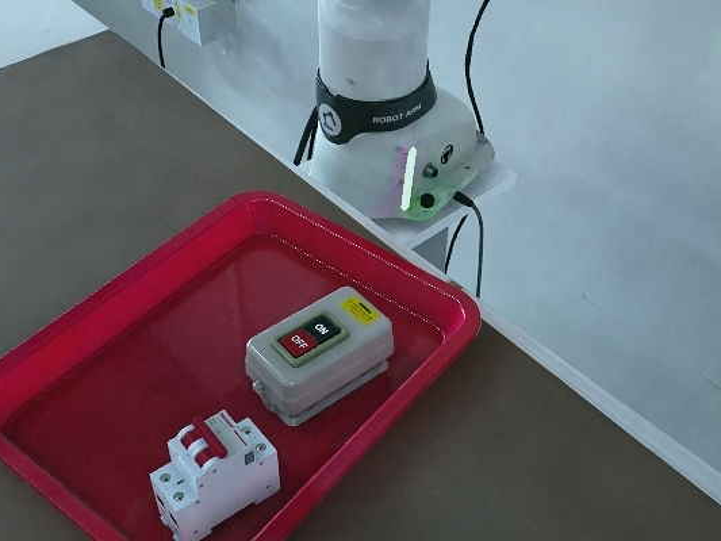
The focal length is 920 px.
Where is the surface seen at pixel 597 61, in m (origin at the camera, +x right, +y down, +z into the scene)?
(0.332, -0.293, 1.285)

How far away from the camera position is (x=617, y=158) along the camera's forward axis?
1.339 m

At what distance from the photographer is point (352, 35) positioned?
0.870 metres

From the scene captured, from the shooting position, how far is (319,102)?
952 mm

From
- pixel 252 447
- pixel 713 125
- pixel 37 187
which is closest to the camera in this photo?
pixel 252 447

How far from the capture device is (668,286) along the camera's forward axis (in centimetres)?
137.7

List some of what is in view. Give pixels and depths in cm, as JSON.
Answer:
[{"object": "white circuit breaker", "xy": [236, 472], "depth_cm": 59.8}, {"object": "grey switch box", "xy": [338, 356], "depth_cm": 66.9}]

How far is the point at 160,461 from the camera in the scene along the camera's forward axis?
66.2cm

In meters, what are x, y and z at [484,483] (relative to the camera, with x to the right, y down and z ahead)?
(0.089, 0.152, 0.654)

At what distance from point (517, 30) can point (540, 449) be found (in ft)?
2.819

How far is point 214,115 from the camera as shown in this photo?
3.239 ft

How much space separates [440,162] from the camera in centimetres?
101.9

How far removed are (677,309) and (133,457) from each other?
3.180 ft

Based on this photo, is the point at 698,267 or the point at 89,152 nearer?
the point at 89,152

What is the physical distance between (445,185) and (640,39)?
1.291 ft

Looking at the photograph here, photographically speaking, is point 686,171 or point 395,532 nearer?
point 395,532

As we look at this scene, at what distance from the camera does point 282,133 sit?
205.7 cm

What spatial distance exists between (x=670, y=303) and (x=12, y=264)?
970 millimetres
